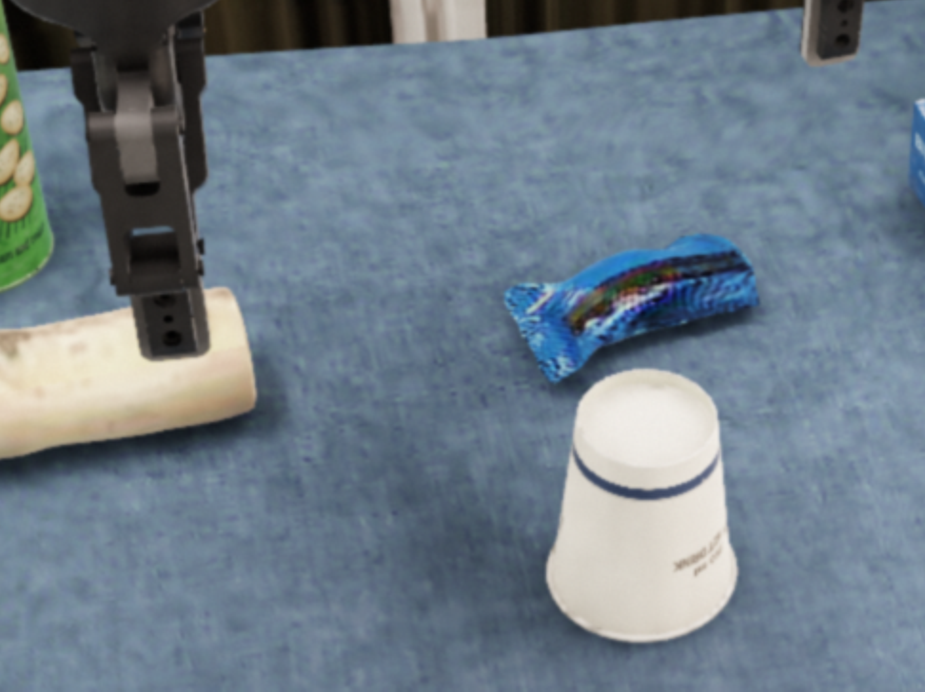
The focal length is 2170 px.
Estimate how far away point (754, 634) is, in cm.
83.9
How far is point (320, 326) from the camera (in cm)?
97.4
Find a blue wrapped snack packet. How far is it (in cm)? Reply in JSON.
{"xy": [697, 267], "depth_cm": 97.9}
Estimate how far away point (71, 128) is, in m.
1.087
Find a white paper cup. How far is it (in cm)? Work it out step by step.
Pixel: (642, 455)
Opposite edges: (627, 640), (680, 376)
Span in the image = √((680 - 627)² + (640 - 376)²) = 269 px
Real span ≈ 10.4 cm
Distance from the camera = focal length · real span / span in the image = 2170 · 10.4 / 269 = 83.9 cm
